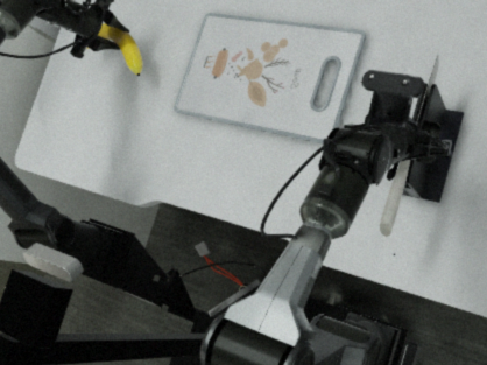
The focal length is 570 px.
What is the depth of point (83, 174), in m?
1.28
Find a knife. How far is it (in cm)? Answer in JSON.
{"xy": [389, 223], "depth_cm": 82.9}
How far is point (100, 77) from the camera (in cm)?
131.3
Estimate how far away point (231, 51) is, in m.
1.17
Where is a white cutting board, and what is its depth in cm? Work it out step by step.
Position in the image: (258, 81)
Opposite edges: (257, 130), (281, 21)
Size in the image = √((281 − 257)² + (130 − 21)²) = 112 px
Real size ≈ 22.6 cm
Depth = focal length × real size ÷ size in the image = 570 × 22.6 ÷ 112 = 115.0 cm
